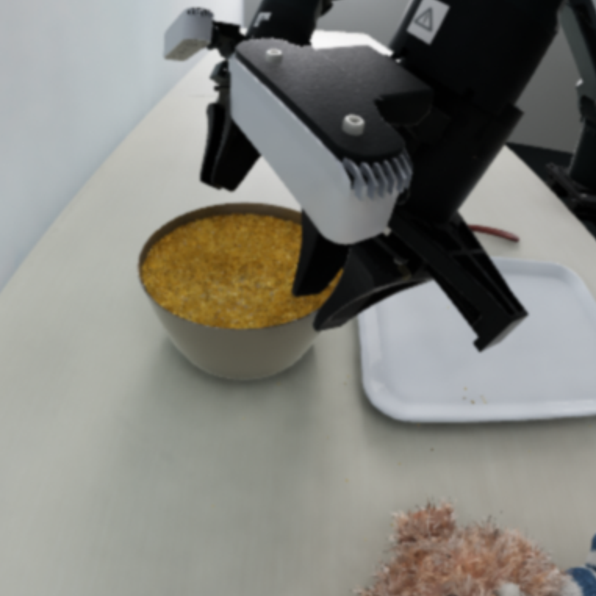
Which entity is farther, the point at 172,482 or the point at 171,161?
the point at 171,161

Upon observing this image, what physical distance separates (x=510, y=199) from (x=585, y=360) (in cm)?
31.0

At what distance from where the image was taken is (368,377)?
304mm

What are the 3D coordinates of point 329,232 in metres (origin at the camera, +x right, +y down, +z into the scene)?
(0.009, -0.018, 0.116)

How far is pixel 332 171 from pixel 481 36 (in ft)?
0.261

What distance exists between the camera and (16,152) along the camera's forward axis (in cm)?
35.9

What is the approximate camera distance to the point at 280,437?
27.8 centimetres

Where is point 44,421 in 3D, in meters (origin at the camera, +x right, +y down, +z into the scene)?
(-0.176, 0.092, 0.261)

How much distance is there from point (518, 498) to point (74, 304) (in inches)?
15.33

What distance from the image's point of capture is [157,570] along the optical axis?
0.659 ft

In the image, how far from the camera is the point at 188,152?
61.8 cm

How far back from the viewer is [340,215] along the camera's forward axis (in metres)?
0.109

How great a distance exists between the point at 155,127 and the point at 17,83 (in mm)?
381

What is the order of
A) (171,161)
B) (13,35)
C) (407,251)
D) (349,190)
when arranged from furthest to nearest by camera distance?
(171,161) > (13,35) > (407,251) > (349,190)

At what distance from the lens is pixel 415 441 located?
11.02 inches

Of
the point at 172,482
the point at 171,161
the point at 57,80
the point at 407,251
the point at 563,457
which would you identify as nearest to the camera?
the point at 407,251

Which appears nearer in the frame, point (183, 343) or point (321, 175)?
point (321, 175)

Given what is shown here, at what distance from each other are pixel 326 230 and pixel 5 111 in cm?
39.6

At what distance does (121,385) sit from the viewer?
29.5 centimetres

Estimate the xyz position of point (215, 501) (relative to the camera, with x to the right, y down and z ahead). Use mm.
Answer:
(-47, 124, 239)

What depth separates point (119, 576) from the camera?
19.4cm

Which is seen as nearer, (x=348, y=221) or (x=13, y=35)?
(x=348, y=221)

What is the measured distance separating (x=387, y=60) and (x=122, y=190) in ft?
1.533
